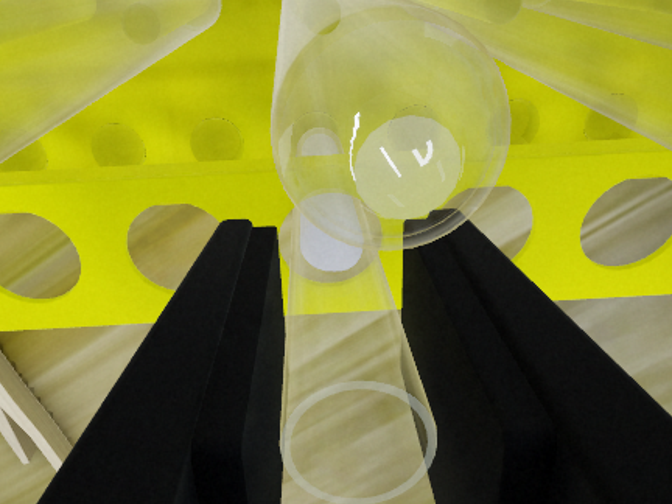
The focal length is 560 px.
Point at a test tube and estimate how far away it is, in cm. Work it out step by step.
Location: (357, 336)
Endpoints: (285, 354), (413, 361)
Span in the image = √((413 - 285)² + (361 - 354)²) = 128 px
Actual span ≈ 1.4 cm
Distance = focal length × actual span / span in the image = 560 × 1.4 / 128 = 6.1 cm
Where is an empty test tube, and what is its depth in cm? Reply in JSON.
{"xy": [437, 136], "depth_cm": 2.9}
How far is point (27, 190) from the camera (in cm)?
10.9
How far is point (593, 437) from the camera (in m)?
0.031
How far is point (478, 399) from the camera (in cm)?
3.9
